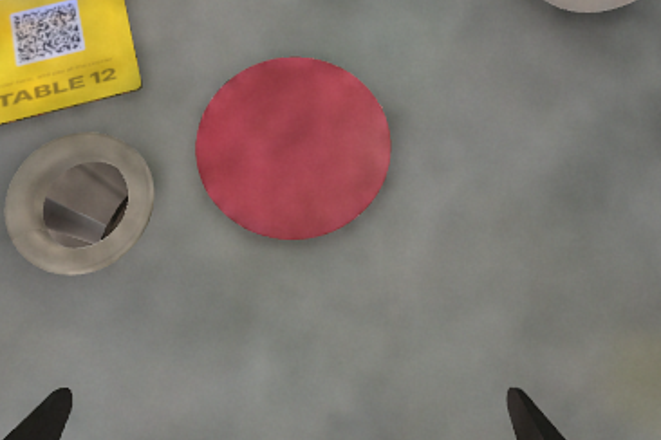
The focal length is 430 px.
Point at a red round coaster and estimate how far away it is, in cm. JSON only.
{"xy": [331, 136], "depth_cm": 20.5}
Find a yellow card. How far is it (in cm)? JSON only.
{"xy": [74, 31], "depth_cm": 22.1}
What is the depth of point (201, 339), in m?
0.187
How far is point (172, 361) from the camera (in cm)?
18.5
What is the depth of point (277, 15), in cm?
22.4
